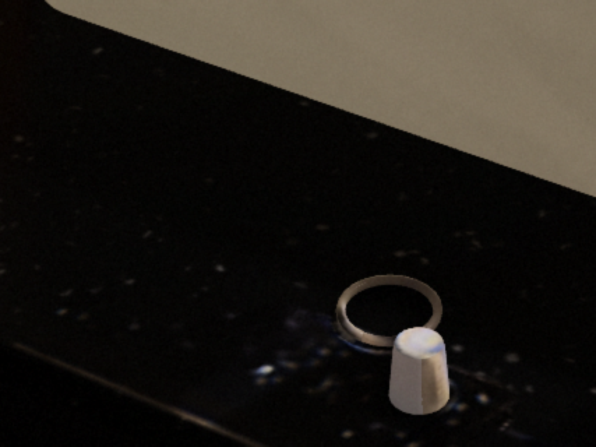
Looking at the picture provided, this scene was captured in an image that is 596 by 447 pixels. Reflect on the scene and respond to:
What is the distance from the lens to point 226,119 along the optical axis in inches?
31.11

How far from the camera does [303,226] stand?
29.49 inches

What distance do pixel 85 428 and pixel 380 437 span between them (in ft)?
0.269

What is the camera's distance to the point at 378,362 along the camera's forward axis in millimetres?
703

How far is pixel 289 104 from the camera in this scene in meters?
0.795

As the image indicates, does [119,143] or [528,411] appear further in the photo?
[119,143]

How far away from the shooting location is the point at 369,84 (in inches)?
30.65

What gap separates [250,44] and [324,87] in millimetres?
26

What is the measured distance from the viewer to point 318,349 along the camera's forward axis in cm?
70.8

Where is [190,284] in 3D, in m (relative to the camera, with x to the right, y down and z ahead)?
(-0.029, 0.016, 0.731)

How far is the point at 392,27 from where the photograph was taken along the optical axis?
0.757 meters

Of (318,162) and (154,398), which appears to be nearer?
(154,398)

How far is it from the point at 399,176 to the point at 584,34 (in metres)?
0.077

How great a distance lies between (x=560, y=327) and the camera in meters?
0.712

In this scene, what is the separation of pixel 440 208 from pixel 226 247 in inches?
2.37

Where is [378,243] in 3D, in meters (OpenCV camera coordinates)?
(0.022, 0.005, 0.742)

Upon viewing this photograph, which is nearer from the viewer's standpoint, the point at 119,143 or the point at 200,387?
the point at 200,387
